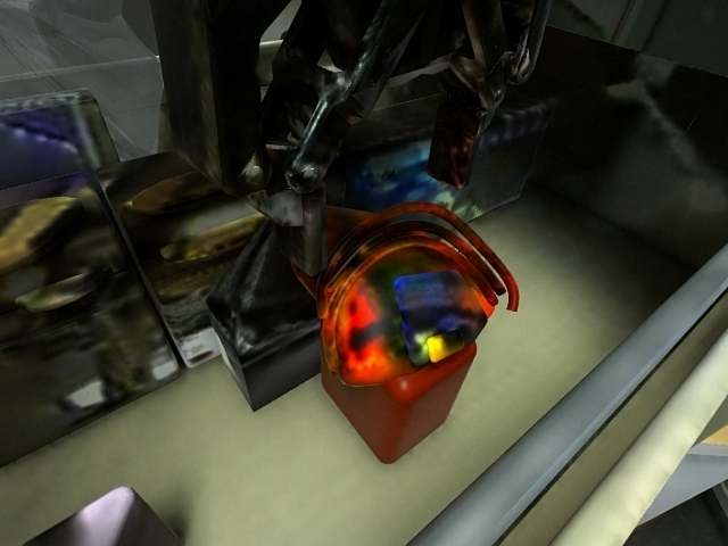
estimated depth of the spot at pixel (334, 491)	22.8 cm
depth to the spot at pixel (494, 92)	16.4 cm
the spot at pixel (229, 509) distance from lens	21.9 cm
